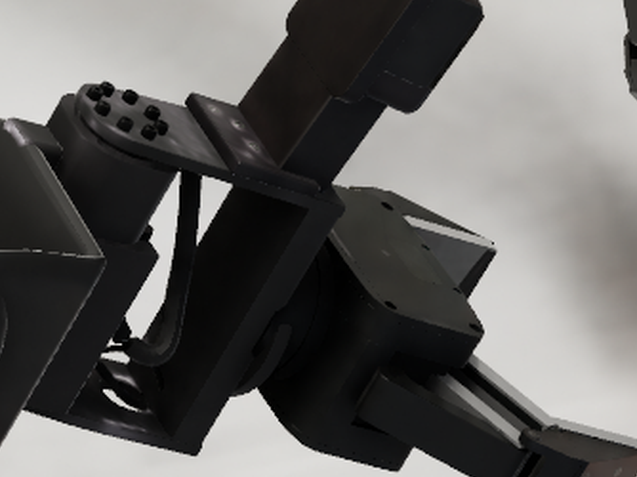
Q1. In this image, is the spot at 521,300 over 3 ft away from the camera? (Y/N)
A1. Y.

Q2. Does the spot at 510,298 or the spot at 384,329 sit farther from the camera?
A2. The spot at 510,298.

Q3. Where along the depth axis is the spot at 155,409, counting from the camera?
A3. 4.8 ft.

